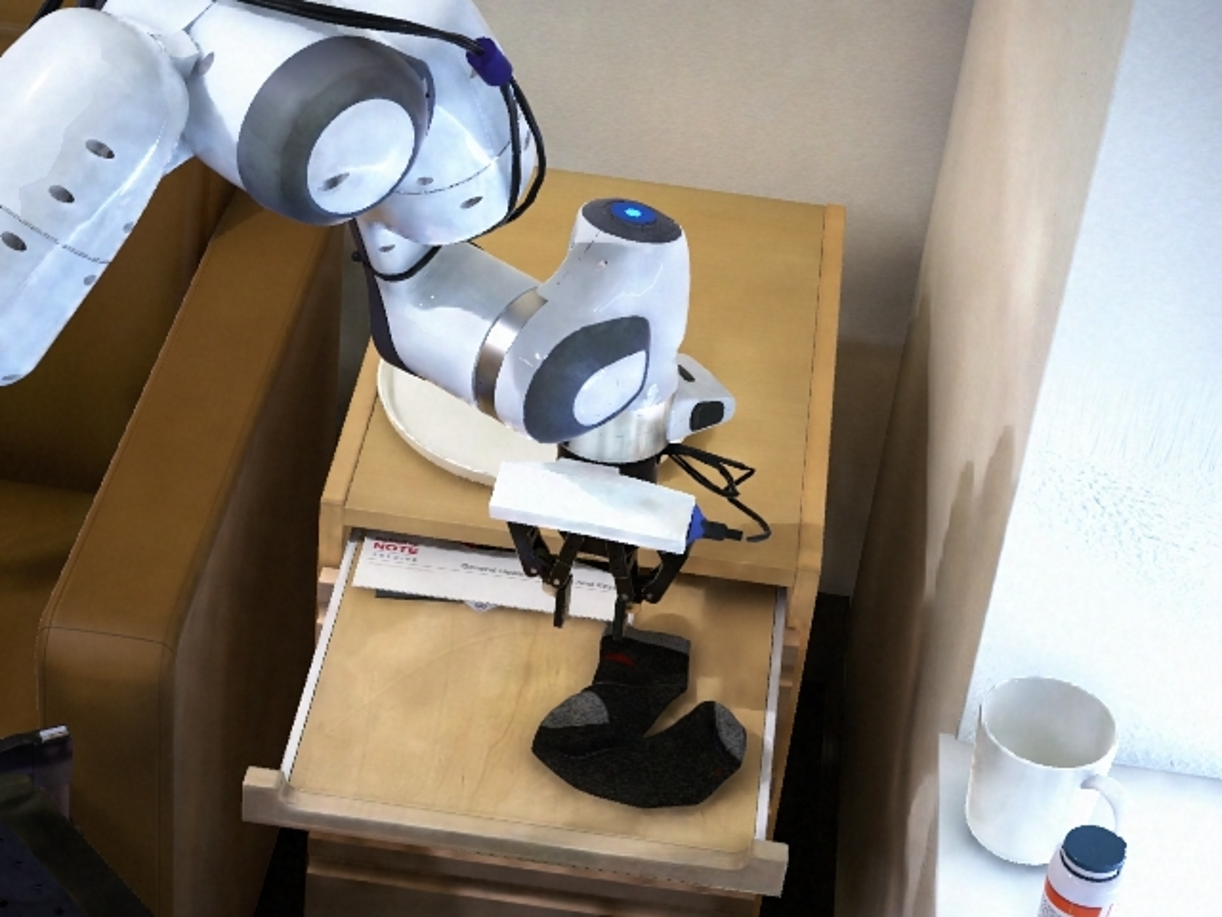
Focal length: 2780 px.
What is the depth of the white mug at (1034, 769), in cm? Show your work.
Actual size ≈ 9.0 cm
Endpoints: (972, 769), (1109, 769)
Size in the image = 1109 - 972 = 137 px
Depth = focal length · actual size / size in the image = 2780 · 9.0 / 137 = 182.6 cm
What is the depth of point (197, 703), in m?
2.212
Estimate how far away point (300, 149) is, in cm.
142.3
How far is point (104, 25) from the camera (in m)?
1.413
